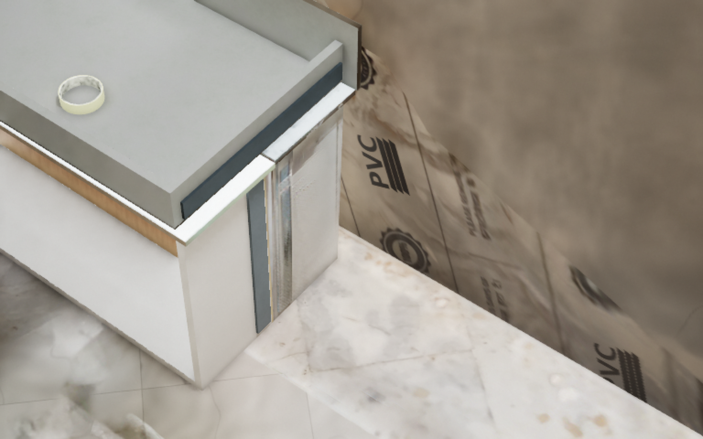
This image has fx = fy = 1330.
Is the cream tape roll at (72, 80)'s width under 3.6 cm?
No
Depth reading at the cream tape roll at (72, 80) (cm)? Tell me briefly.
About 250 cm.
